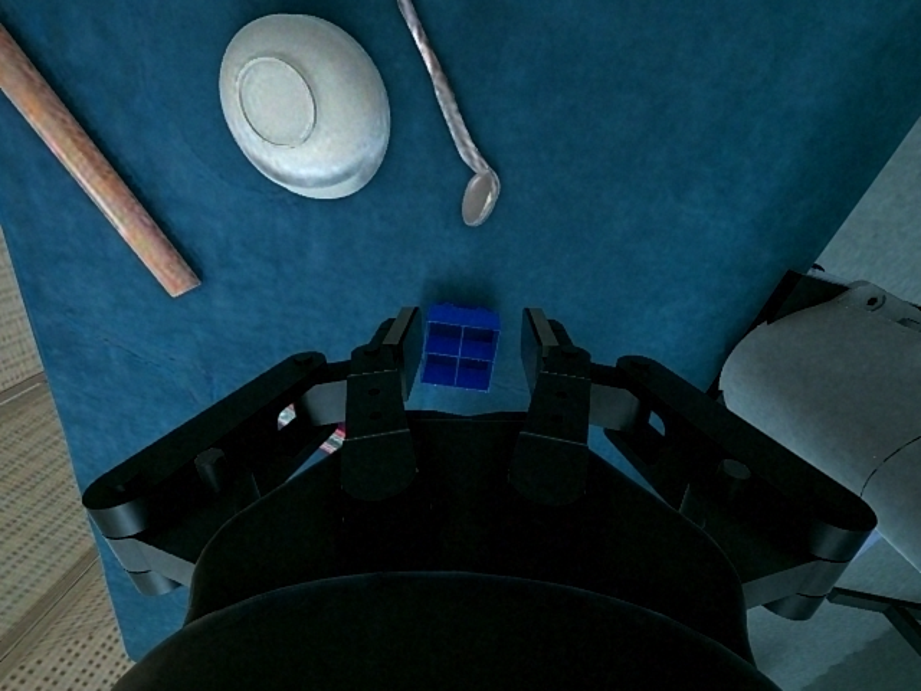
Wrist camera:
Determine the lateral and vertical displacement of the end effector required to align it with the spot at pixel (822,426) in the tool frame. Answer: The in-plane displacement from the gripper axis to the spot at pixel (822,426) amounts to 263mm to the right and 117mm down.
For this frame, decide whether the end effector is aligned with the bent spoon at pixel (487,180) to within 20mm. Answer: No
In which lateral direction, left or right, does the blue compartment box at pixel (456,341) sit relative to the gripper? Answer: In this image, the blue compartment box sits on the gripper's left.
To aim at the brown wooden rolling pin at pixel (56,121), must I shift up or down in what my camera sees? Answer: The gripper, to aim squarely at the brown wooden rolling pin, must move in the image up.
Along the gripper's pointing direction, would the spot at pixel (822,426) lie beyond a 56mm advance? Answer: Yes
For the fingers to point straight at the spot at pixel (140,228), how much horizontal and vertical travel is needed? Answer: To face the spot at pixel (140,228) head-on, the hand should translate 284mm to the left and 9mm up.
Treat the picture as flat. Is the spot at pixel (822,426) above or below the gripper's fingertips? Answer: The spot at pixel (822,426) appears below the gripper's fingertips in the picture.
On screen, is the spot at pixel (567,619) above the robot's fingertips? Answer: No.
